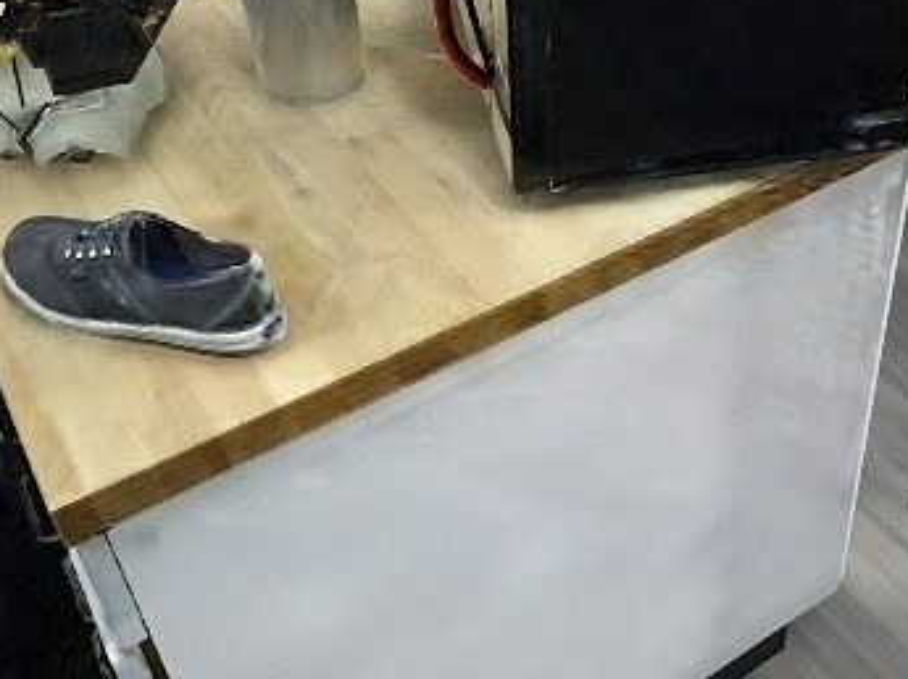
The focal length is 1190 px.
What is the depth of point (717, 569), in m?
1.344
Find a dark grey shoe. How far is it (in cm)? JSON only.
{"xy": [61, 275], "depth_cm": 85.3}
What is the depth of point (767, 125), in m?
0.952
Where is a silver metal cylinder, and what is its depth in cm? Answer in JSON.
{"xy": [325, 67], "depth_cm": 108.1}
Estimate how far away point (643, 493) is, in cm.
117.3
